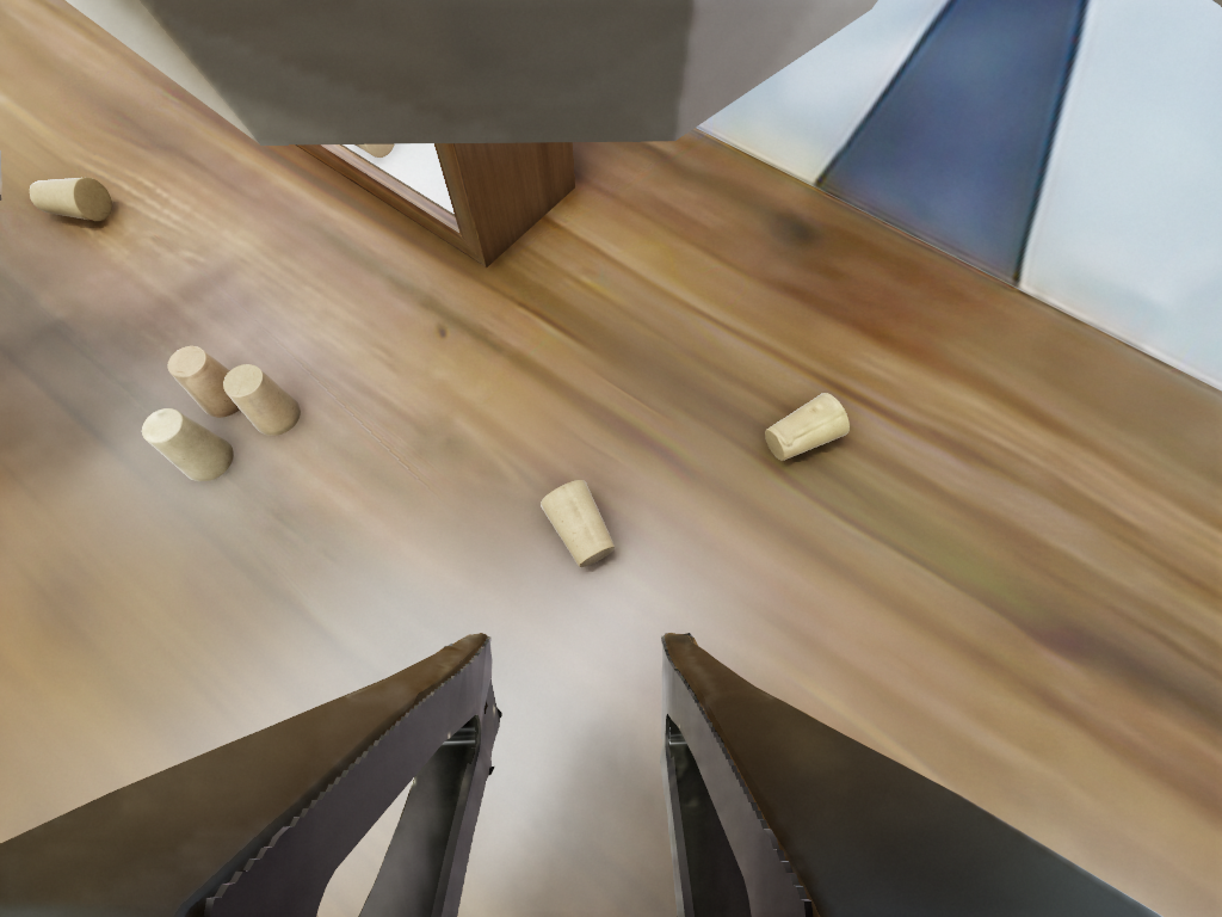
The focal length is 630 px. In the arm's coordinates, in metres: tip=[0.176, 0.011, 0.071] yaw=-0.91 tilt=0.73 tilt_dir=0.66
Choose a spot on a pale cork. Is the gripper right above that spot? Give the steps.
Pale cork: pixel (192, 457)
Where the gripper would land: (596, 717)
Gap right in the image ≈ -0.166 m
Gap up in the image ≈ 0.099 m
Image right, in the arm's axes = (cos(yaw), sin(yaw)) = (cos(-0.91), sin(-0.91)) = (0.614, -0.790)
Image up, in the arm's axes = (-sin(yaw), cos(yaw)) = (0.790, 0.614)
Move = gap right · image right + gap up · image up = -0.166 · (0.614, -0.790) + 0.099 · (0.790, 0.614) = (-0.024, 0.192) m
Target = tip + move = (0.176, 0.011) + (-0.024, 0.192) = (0.152, 0.203) m
Length of the move = √((-0.024)² + 0.192²) = 0.193 m
Lined up (within 0.02 m)? 0.193 ≥ 0.02, so no
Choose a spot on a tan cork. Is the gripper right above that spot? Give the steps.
Tan cork: pixel (571, 499)
Where the gripper would land: (596, 717)
Gap right in the image ≈ -0.011 m
Gap up in the image ≈ 0.079 m
Image right, in the arm's axes = (cos(yaw), sin(yaw)) = (cos(-0.91), sin(-0.91)) = (0.614, -0.790)
Image up, in the arm's axes = (-sin(yaw), cos(yaw)) = (0.790, 0.614)
Move = gap right · image right + gap up · image up = -0.011 · (0.614, -0.790) + 0.079 · (0.790, 0.614) = (0.056, 0.057) m
Target = tip + move = (0.176, 0.011) + (0.056, 0.057) = (0.232, 0.068) m
Length of the move = √(0.056² + 0.057²) = 0.080 m
Lined up (within 0.02 m)? 0.080 ≥ 0.02, so no
